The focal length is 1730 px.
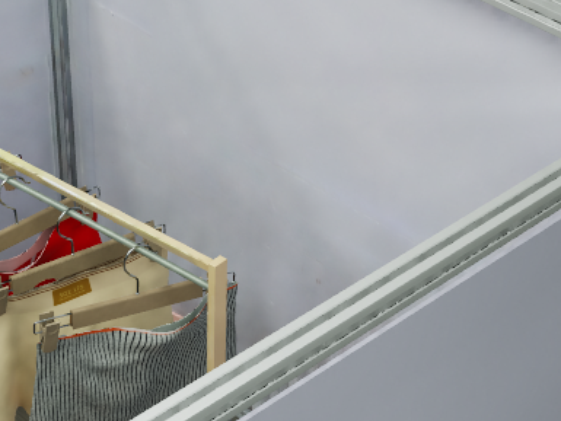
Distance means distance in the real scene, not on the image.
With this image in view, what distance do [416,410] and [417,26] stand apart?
26.92 inches

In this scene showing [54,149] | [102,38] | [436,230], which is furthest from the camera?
[54,149]

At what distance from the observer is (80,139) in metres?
2.90

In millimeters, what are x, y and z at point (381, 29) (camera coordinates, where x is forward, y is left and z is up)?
(2220, -129, 232)

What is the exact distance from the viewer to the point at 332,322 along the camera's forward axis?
143.5 cm

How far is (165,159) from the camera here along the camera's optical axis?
2731mm

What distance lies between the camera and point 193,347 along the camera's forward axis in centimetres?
235.5

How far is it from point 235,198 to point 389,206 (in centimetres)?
35.1

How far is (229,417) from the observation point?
1378 mm

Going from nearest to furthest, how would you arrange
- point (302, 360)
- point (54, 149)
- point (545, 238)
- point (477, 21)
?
point (302, 360) → point (545, 238) → point (477, 21) → point (54, 149)

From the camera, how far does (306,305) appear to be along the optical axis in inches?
102.25

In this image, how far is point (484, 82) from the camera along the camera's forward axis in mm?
2116

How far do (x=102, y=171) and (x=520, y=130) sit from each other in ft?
3.24

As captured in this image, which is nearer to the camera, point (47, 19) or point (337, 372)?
point (337, 372)

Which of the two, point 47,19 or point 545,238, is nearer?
point 545,238

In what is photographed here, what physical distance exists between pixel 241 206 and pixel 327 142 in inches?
10.67

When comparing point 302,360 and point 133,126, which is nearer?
point 302,360

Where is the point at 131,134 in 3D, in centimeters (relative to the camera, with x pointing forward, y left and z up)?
(277.7, 24.0, 12.2)

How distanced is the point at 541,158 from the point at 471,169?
0.13 metres

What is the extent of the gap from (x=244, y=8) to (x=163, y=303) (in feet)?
1.44

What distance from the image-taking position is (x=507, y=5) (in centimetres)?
198.5

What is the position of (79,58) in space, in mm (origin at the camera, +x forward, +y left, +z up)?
(2805, 328, 247)

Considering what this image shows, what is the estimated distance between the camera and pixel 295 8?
2334mm
